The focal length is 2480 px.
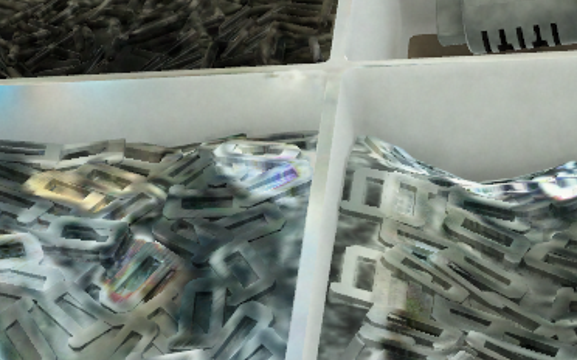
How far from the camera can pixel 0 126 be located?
35.3cm

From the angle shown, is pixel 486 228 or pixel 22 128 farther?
pixel 22 128

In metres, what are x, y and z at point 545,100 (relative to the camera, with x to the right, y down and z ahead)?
(0.035, -0.011, 0.343)

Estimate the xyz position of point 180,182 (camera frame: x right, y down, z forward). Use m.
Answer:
(-0.015, 0.000, 0.340)

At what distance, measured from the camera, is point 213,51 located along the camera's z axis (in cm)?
37.7

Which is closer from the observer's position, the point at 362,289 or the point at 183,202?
the point at 362,289

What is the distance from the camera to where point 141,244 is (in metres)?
0.333

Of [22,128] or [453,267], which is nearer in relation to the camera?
[453,267]

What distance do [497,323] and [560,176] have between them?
3.6 centimetres

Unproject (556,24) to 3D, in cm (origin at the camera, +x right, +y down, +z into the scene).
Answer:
(4.5, -2.6, 41.9)

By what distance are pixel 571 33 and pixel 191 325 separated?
118 millimetres

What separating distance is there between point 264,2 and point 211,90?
0.137ft

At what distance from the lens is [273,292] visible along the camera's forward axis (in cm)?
31.9

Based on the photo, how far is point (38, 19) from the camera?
403mm

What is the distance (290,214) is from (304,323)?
3.9 cm

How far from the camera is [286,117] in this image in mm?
348

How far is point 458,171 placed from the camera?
0.350 metres

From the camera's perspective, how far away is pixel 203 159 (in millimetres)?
344

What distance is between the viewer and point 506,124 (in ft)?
1.133

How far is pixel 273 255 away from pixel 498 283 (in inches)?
1.16
